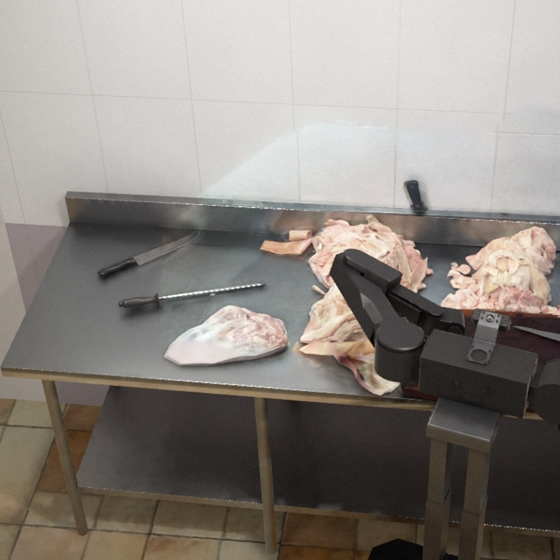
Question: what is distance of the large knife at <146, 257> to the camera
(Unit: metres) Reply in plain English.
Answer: 3.71 m from the camera.

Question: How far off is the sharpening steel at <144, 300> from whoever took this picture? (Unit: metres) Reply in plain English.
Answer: Somewhere near 3.52 m.

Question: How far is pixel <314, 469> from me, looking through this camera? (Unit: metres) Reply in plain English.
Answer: The camera is 3.89 m from pixel <314, 469>.

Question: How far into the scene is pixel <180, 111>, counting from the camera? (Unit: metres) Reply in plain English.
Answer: It's roughly 3.59 m from the lens.

